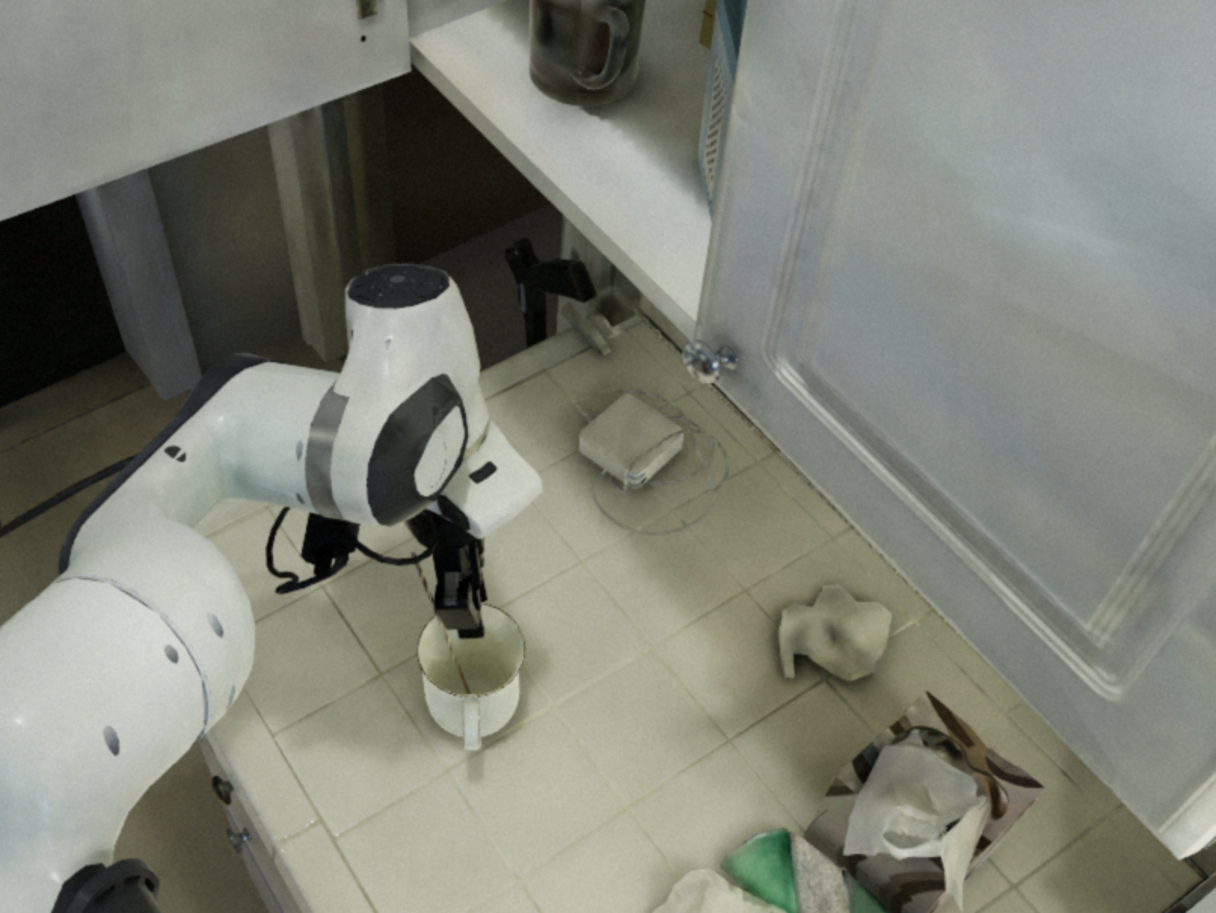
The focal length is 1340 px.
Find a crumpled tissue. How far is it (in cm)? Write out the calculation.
Position in the image: (853, 628)
Endpoints: (778, 628), (888, 636)
Size in pixels = sqrt((888 - 778)^2 + (636 - 628)^2) = 110 px
Physical size ≈ 9.6 cm
Distance from the camera = focal length * physical size / size in pixels = 1340 * 9.6 / 110 = 116.9 cm
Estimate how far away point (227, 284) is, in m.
2.519
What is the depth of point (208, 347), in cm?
260.7
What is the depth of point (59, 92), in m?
0.882
